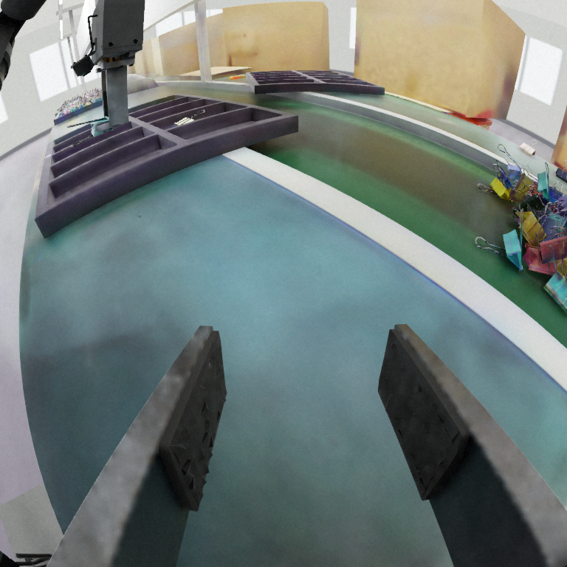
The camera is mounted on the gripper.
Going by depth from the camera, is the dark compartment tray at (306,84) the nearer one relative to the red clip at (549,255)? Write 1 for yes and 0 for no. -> 0
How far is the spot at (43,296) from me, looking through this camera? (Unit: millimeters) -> 189mm.
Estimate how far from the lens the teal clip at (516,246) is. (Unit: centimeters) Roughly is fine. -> 23cm.
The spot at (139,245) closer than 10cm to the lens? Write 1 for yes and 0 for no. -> 0
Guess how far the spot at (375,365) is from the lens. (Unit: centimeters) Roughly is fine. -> 15cm.
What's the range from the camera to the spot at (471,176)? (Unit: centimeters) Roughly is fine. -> 39cm.
